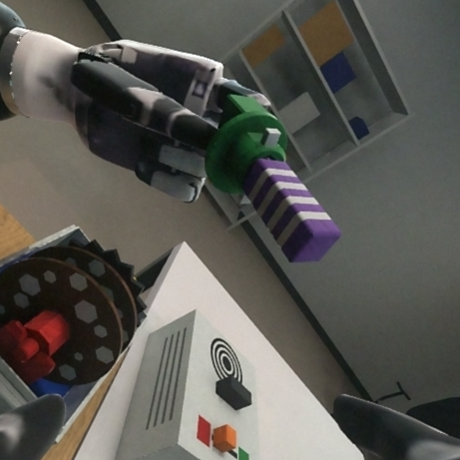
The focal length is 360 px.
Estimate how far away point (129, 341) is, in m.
0.303
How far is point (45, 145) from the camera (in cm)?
175.8
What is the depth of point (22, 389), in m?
0.248
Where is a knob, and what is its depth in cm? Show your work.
Position in the image: (44, 326)
Edge pixels: (25, 324), (53, 352)
Span in pixels = sqrt((53 - 25)**2 + (352 - 324)**2) = 40 px
Real span ~ 2.8 cm
Depth = focal length * real span / span in pixels = 360 * 2.8 / 40 = 25.2 cm
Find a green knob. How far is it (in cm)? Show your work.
Position in the image: (255, 141)
Edge pixels: (231, 193), (264, 107)
Span in pixels = sqrt((264 - 231)**2 + (193 - 107)**2) = 92 px
Real span ~ 4.3 cm
Depth = focal length * real span / span in pixels = 360 * 4.3 / 92 = 16.8 cm
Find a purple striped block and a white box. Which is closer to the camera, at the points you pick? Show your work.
Purple striped block: pixel (289, 198), depth ~ 14.0 cm
White box: pixel (177, 385), depth ~ 36.1 cm
Depths: 14.0 < 36.1
Closer to the camera: purple striped block
